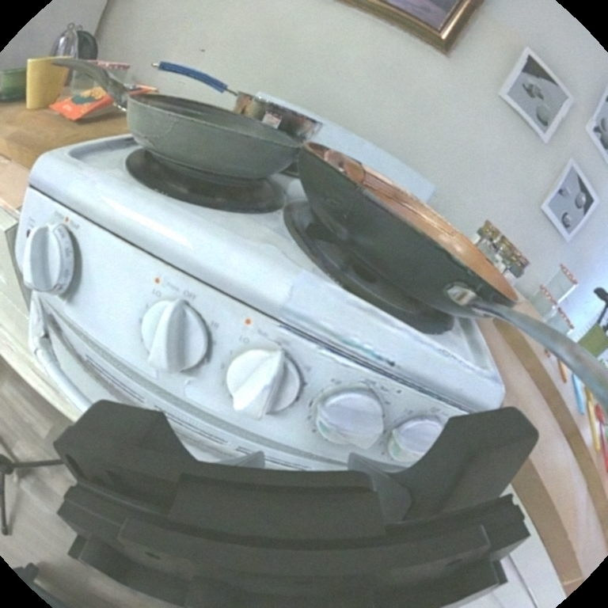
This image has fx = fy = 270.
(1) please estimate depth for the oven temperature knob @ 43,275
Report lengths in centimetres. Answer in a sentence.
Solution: The z-distance from the camera to the oven temperature knob @ 43,275 is 13.9 centimetres.
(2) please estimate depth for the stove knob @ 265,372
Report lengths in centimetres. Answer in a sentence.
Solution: The z-distance from the camera to the stove knob @ 265,372 is 16.3 centimetres.
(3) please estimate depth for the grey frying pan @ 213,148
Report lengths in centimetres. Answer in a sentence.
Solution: The z-distance from the camera to the grey frying pan @ 213,148 is 18.3 centimetres.
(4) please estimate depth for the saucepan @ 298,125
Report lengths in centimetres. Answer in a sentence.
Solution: The z-distance from the camera to the saucepan @ 298,125 is 35.9 centimetres.
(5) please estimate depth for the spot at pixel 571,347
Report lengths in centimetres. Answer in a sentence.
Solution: The z-distance from the camera to the spot at pixel 571,347 is 8.8 centimetres.
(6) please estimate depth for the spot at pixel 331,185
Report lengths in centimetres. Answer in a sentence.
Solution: The z-distance from the camera to the spot at pixel 331,185 is 18.2 centimetres.
